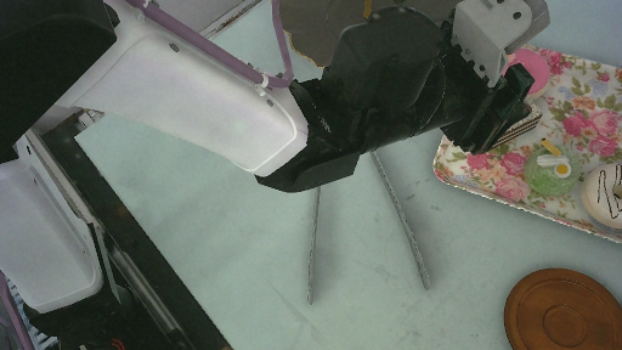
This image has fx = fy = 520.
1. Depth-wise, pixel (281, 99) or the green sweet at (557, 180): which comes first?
pixel (281, 99)
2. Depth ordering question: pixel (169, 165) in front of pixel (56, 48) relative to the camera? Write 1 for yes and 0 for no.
0
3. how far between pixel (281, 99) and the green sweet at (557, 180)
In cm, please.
34.2
